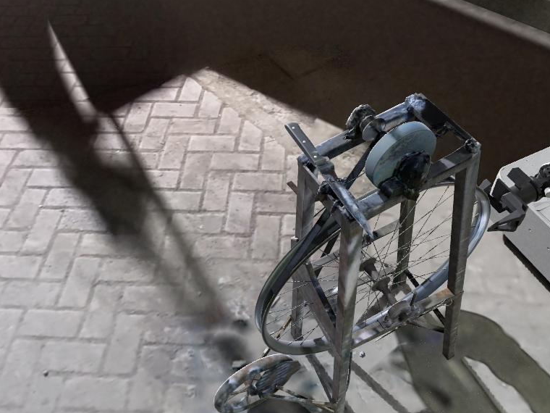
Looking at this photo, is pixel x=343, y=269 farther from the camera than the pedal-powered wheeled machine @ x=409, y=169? Yep
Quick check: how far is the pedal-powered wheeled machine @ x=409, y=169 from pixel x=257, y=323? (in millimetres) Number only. 577
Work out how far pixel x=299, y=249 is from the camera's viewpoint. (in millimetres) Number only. 932
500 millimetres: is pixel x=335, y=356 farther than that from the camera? Yep
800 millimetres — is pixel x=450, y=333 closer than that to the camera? Nope
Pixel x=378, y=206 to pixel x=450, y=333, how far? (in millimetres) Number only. 768
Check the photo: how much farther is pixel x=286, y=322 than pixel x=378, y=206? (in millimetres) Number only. 712
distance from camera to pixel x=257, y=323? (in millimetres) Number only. 1137
